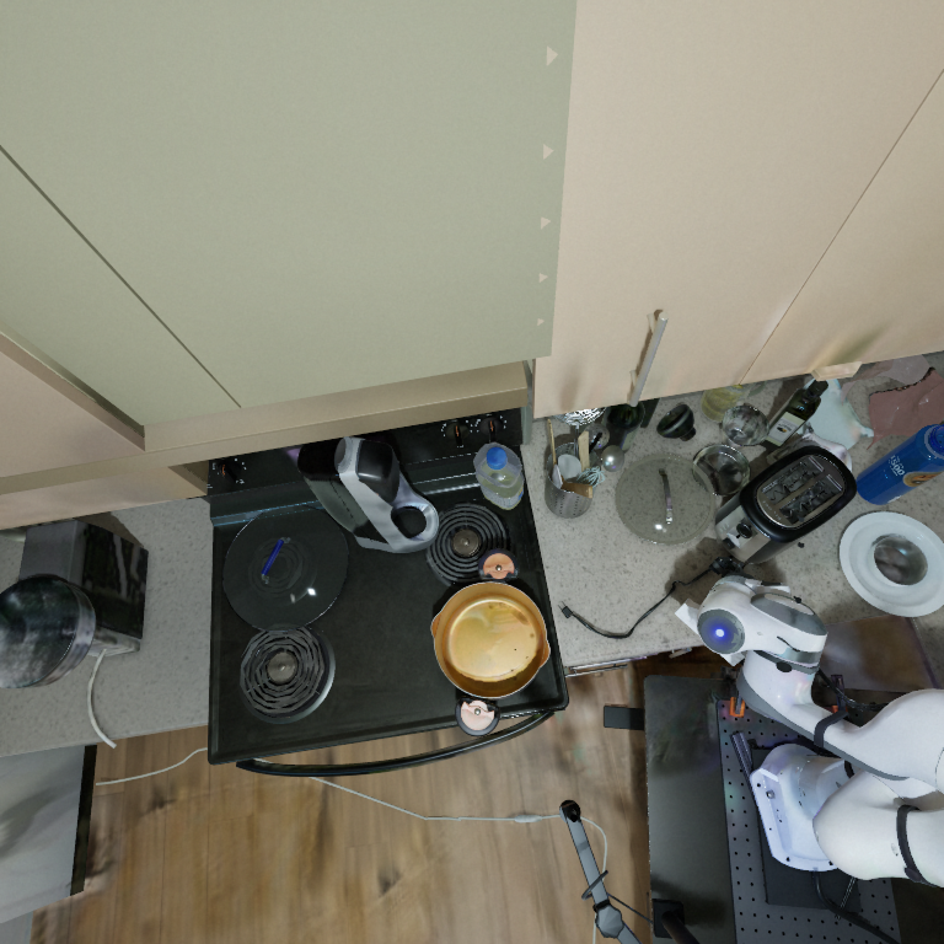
Question: Looking at the picture, what's the actual width of the round glass disc near x=268, y=582?
Answer: About 0.30 meters.

Question: Edge to edge, how wide is the glass pot lid near x=669, y=510?
Answer: About 0.23 meters.

Question: For a 0.34 meters opening, is the toaster near x=767, y=509 narrow enough? Return a boolean.
Answer: True

Question: how far away is the pot near x=505, y=645 from the camera in this shot
Answer: About 1.28 meters.

